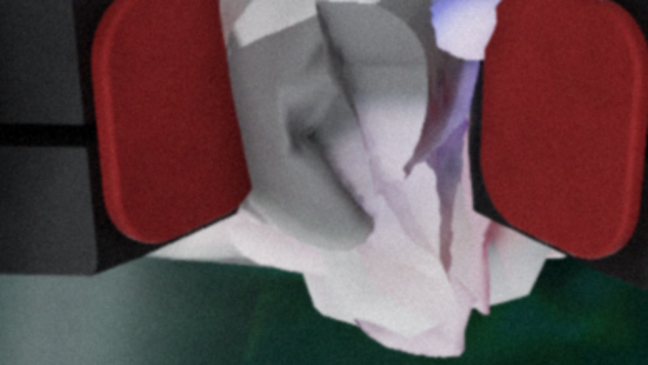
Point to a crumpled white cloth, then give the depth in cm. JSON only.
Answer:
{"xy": [390, 94], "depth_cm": 13.4}

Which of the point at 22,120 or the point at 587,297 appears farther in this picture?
the point at 587,297

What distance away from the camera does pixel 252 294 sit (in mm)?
350

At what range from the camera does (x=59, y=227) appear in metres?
0.13

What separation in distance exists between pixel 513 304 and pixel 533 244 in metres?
0.20

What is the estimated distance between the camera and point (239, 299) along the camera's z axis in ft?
1.15

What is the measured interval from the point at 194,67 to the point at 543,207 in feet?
0.17

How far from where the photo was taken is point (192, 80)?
0.435 feet

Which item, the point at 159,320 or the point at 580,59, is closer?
the point at 580,59

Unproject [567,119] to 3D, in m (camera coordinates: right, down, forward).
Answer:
(0.032, -0.008, 0.123)

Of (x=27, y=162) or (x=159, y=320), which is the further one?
(x=159, y=320)

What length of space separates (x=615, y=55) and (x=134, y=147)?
0.202ft

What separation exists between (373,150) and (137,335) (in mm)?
238

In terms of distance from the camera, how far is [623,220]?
117 mm

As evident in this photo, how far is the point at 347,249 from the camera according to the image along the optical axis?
141 millimetres

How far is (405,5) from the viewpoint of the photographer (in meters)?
0.12

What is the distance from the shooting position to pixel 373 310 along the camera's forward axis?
147 millimetres

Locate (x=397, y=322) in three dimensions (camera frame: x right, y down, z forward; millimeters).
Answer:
(11, 22, 149)
